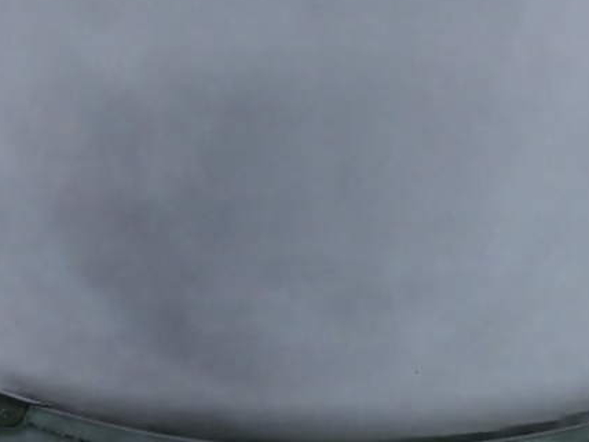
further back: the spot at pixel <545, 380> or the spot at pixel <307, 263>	the spot at pixel <545, 380>
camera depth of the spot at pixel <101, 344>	97 millimeters
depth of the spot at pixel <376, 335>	83 millimeters
